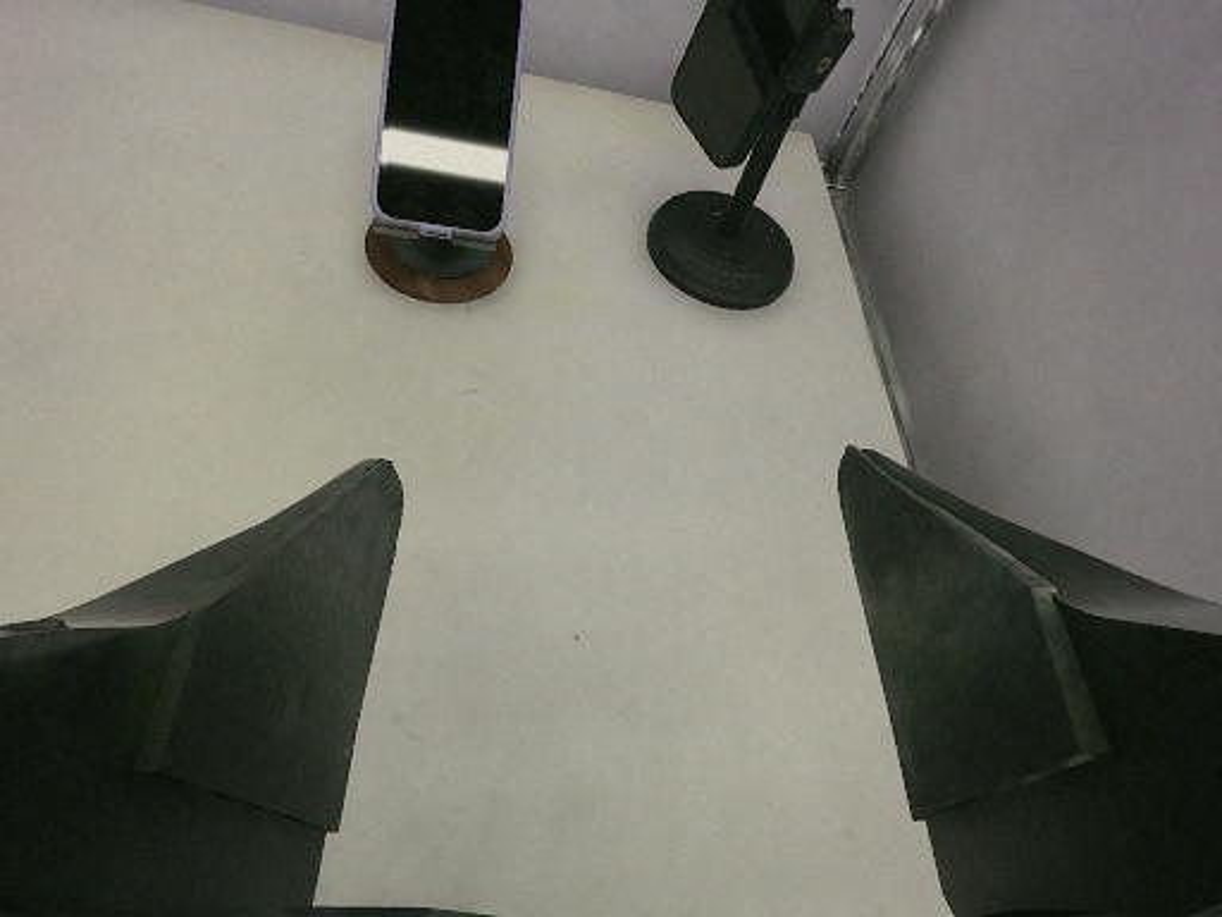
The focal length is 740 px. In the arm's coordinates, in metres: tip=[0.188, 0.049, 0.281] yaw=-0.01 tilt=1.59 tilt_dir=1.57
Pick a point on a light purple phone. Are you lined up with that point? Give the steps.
Light purple phone: pixel (440, 177)
Where the gripper would land if lowered straight down: (495, 734)
Offset right in the image ≈ -0.062 m
Offset up in the image ≈ 0.281 m
Image right, in the arm's axes = (cos(yaw), sin(yaw)) = (cos(-0.01), sin(-0.01)) = (1.000, -0.010)
Image up, in the arm's axes = (-sin(yaw), cos(yaw)) = (0.010, 1.000)
Move = offset right × image right + offset up × image up = -0.062 × (1.000, -0.010) + 0.281 × (0.010, 1.000) = (-0.059, 0.282) m
Goal = tip + move = (0.188, 0.049) + (-0.059, 0.282) = (0.129, 0.331) m
Distance to move = √((-0.059)² + 0.282²) = 0.288 m
Lined up (within 0.02 m)? 0.288 ≥ 0.02, so no
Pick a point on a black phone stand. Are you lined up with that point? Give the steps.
Black phone stand: pixel (707, 263)
Where the gripper would land if lowered straight down: (495, 734)
Offset right in the image ≈ 0.120 m
Offset up in the image ≈ 0.320 m
Image right, in the arm's axes = (cos(yaw), sin(yaw)) = (cos(-0.01), sin(-0.01)) = (1.000, -0.010)
Image up, in the arm's axes = (-sin(yaw), cos(yaw)) = (0.010, 1.000)
Move = offset right × image right + offset up × image up = 0.120 × (1.000, -0.010) + 0.320 × (0.010, 1.000) = (0.123, 0.319) m
Goal = tip + move = (0.188, 0.049) + (0.123, 0.319) = (0.311, 0.368) m
Distance to move = √(0.123² + 0.319²) = 0.342 m
Lined up (within 0.02 m)? 0.342 ≥ 0.02, so no
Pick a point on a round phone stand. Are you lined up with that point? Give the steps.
Round phone stand: pixel (480, 271)
Where the gripper would land if lowered straight down: (495, 734)
Offset right in the image ≈ -0.034 m
Offset up in the image ≈ 0.284 m
Image right, in the arm's axes = (cos(yaw), sin(yaw)) = (cos(-0.01), sin(-0.01)) = (1.000, -0.010)
Image up, in the arm's axes = (-sin(yaw), cos(yaw)) = (0.010, 1.000)
Move = offset right × image right + offset up × image up = -0.034 × (1.000, -0.010) + 0.284 × (0.010, 1.000) = (-0.031, 0.284) m
Goal = tip + move = (0.188, 0.049) + (-0.031, 0.284) = (0.157, 0.333) m
Distance to move = √((-0.031)² + 0.284²) = 0.286 m
Lined up (within 0.02 m)? 0.286 ≥ 0.02, so no
